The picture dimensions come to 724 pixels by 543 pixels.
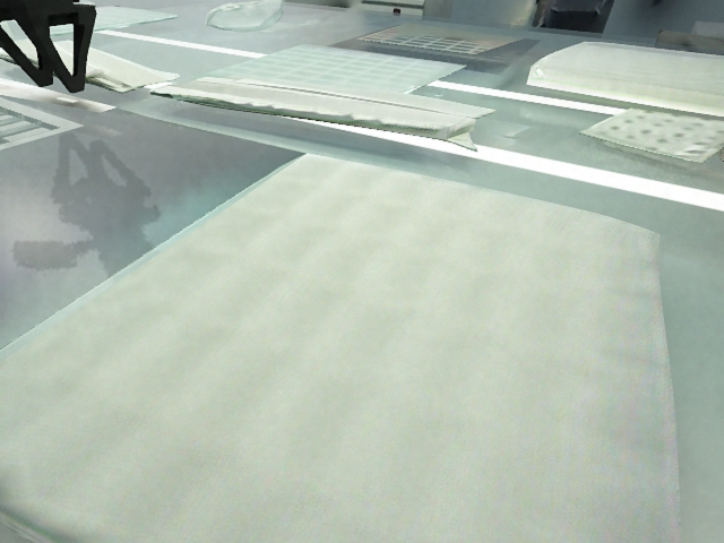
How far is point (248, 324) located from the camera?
172mm

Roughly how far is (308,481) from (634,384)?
0.119 meters

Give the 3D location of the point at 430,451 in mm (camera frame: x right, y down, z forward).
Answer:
(21, 55, 129)

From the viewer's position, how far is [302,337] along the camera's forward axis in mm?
166

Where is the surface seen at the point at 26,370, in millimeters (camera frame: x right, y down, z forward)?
(-120, 35, 151)

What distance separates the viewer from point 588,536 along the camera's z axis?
11.2 centimetres

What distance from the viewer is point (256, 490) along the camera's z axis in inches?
4.70

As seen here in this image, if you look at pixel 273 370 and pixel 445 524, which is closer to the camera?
pixel 445 524

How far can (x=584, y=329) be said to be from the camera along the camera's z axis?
173 mm

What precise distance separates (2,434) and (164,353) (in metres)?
0.051

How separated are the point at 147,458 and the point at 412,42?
0.805 m

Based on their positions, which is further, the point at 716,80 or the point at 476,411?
the point at 716,80

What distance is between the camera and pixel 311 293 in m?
0.187

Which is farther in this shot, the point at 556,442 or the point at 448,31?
the point at 448,31

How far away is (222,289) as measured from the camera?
0.619ft

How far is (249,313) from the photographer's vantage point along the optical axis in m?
0.176

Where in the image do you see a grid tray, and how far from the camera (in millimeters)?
(14, 114), 403 millimeters

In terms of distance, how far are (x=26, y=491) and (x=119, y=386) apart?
0.037 metres
